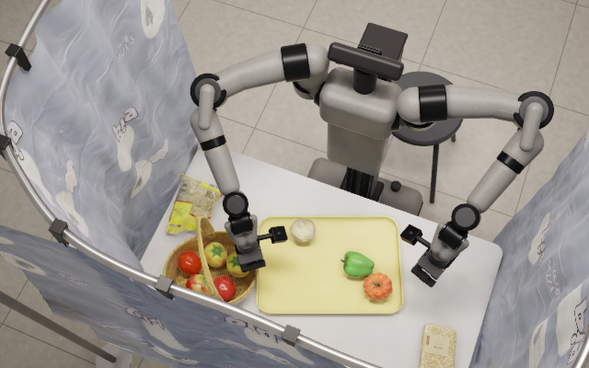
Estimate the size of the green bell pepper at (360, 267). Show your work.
True size ≈ 8.8 cm
Endpoints: (344, 259), (371, 272)
Size in the image = √((371 - 344)² + (272 - 259)²) = 30 px
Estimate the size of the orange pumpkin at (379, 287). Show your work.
True size ≈ 8.0 cm
Endpoints: (368, 276), (388, 297)
Size in the image = √((388 - 368)² + (297 - 276)²) = 29 px
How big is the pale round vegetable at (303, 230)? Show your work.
True size ≈ 7.6 cm
Endpoints: (290, 230), (315, 230)
Size in the image = 315 - 290 = 25 px
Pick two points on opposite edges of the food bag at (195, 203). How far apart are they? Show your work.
True size ≈ 16.1 cm
Endpoints: (189, 230), (202, 181)
Size in the image = √((202 - 189)² + (230 - 181)²) = 51 px
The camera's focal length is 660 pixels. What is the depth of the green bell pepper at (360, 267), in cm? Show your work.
Depth = focal length · true size / size in the image = 660 · 8.8 / 30 = 193.6 cm
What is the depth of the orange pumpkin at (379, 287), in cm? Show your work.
Depth = focal length · true size / size in the image = 660 · 8.0 / 29 = 182.1 cm
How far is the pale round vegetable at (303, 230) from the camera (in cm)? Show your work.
Depth = focal length · true size / size in the image = 660 · 7.6 / 25 = 200.6 cm
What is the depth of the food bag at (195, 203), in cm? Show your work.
Depth = focal length · true size / size in the image = 660 · 16.1 / 51 = 208.4 cm
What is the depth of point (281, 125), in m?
2.993
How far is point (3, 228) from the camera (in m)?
1.079
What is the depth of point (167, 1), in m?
1.663
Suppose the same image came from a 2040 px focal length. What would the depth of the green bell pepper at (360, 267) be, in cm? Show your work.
Depth = focal length · true size / size in the image = 2040 · 8.8 / 30 = 598.4 cm
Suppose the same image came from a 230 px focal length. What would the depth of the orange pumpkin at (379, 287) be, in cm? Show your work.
Depth = focal length · true size / size in the image = 230 · 8.0 / 29 = 63.4 cm
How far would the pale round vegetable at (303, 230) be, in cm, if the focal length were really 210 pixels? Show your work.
Depth = focal length · true size / size in the image = 210 · 7.6 / 25 = 63.8 cm
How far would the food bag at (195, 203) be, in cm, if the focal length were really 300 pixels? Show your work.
Depth = focal length · true size / size in the image = 300 · 16.1 / 51 = 94.7 cm
